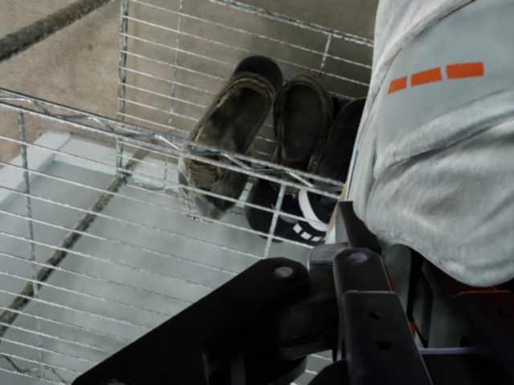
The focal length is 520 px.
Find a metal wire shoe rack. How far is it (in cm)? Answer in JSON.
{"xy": [98, 206], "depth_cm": 92.7}
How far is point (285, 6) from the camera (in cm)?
94.4
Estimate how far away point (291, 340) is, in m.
0.124
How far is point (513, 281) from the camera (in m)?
0.122
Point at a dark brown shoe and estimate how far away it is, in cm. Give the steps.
Location: (257, 75)
Endpoints: (218, 94), (268, 115)
Size in the image = √((268 - 218)² + (115 - 94)²) = 54 px
Actual size ≈ 8.8 cm
Depth = focal length × actual size / size in the image = 520 × 8.8 / 54 = 84.7 cm
